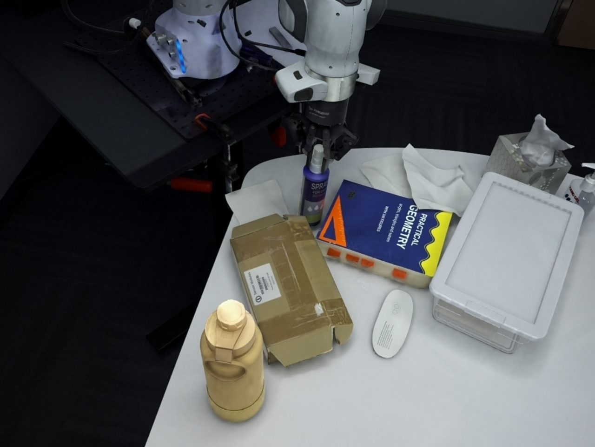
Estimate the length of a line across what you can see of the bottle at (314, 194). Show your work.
Real span ≈ 5.0 cm
Edge pixels: (300, 192), (325, 196)
Span in pixels = √((325 − 300)² + (196 − 192)²) = 25 px
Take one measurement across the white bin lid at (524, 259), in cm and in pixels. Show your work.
Real span ≈ 20.6 cm
Edge pixels: (453, 232), (565, 276)
Span in pixels = √((565 − 453)² + (276 − 232)²) = 120 px
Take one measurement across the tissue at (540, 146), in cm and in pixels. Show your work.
Real span ≈ 7.3 cm
Edge pixels: (530, 157), (554, 132)
Span in pixels = √((554 − 530)² + (157 − 132)²) = 35 px
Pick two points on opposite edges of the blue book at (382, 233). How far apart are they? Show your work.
Real span ≈ 23.8 cm
Edge pixels: (326, 215), (440, 252)
Span in pixels = √((440 − 326)² + (252 − 215)²) = 120 px
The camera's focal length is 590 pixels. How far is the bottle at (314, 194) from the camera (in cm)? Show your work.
Distance from the camera = focal length × real span ÷ span in pixels = 590 × 5.0 ÷ 25 = 118.0 cm
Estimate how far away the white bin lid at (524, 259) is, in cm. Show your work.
Distance from the camera = focal length × real span ÷ span in pixels = 590 × 20.6 ÷ 120 = 101.3 cm
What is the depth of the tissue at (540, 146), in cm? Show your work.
Distance from the camera = focal length × real span ÷ span in pixels = 590 × 7.3 ÷ 35 = 123.1 cm
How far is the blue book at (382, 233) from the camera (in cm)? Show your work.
Distance from the camera = focal length × real span ÷ span in pixels = 590 × 23.8 ÷ 120 = 117.0 cm
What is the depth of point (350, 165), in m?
1.35
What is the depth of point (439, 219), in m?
1.20
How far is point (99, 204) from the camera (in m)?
2.18
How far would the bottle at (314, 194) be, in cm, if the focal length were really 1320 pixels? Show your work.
Distance from the camera = focal length × real span ÷ span in pixels = 1320 × 5.0 ÷ 25 = 264.0 cm
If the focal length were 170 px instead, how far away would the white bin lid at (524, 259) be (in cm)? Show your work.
Distance from the camera = focal length × real span ÷ span in pixels = 170 × 20.6 ÷ 120 = 29.2 cm
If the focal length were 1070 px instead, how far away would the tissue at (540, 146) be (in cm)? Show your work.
Distance from the camera = focal length × real span ÷ span in pixels = 1070 × 7.3 ÷ 35 = 223.2 cm
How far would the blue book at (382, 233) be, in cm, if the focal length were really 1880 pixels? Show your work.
Distance from the camera = focal length × real span ÷ span in pixels = 1880 × 23.8 ÷ 120 = 372.9 cm
